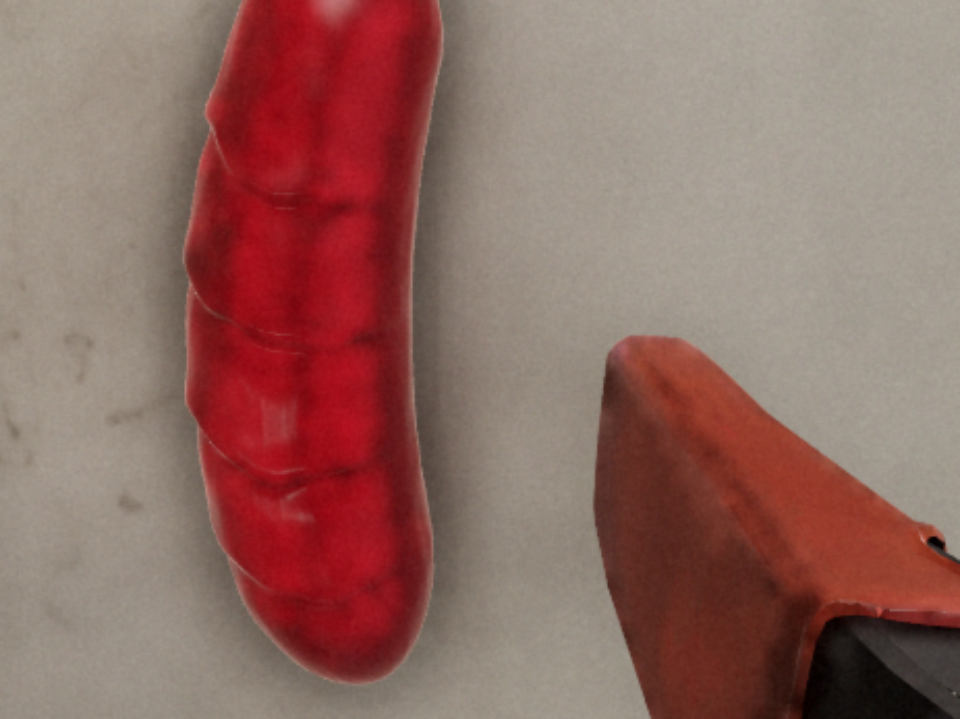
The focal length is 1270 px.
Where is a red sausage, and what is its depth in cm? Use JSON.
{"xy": [309, 407], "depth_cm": 14.8}
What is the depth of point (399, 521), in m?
0.154
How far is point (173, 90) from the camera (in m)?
0.173
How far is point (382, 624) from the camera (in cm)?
15.4
